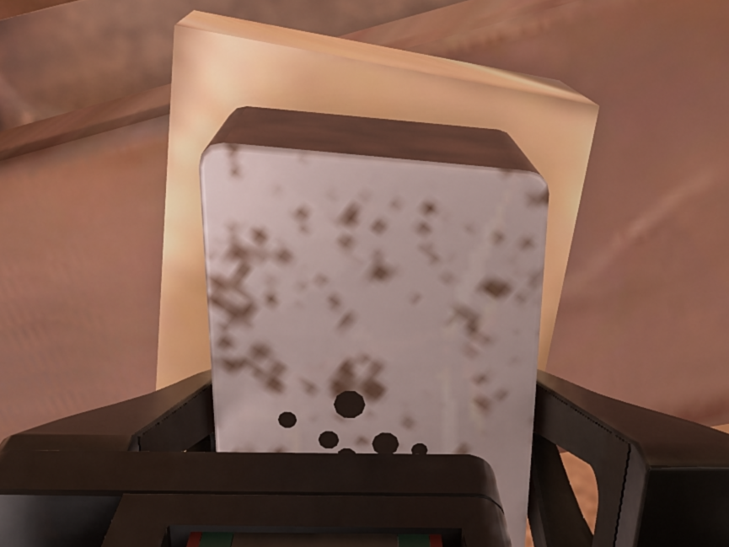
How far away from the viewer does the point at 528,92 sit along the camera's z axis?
19.7 cm

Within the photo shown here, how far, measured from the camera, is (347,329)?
0.159 m

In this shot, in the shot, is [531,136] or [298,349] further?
[531,136]

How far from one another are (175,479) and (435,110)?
0.115 metres

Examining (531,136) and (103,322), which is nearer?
(531,136)

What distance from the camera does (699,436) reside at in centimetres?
12.7

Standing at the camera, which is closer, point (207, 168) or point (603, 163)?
point (207, 168)

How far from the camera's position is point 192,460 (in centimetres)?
11.3

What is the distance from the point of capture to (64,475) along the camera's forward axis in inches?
4.34

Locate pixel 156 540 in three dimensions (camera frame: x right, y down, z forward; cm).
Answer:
(-2.4, 3.0, 9.9)

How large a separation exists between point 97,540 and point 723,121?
0.641 ft

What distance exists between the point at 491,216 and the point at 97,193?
128 millimetres

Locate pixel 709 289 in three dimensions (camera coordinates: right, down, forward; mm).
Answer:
(99, 5, 253)

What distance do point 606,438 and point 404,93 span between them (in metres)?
0.095

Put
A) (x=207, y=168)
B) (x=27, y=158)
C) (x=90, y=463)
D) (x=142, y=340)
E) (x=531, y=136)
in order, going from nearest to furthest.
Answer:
(x=90, y=463), (x=207, y=168), (x=531, y=136), (x=27, y=158), (x=142, y=340)

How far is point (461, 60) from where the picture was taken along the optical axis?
0.227 metres

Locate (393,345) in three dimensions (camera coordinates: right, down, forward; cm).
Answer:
(0.5, 1.3, 16.0)

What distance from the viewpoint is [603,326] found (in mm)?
256

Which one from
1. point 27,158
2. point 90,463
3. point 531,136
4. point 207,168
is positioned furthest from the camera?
point 27,158

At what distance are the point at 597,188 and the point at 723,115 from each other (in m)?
0.038

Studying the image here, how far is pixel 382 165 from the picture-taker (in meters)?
0.148

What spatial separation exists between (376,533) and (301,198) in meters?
0.066

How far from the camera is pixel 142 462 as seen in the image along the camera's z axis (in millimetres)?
113
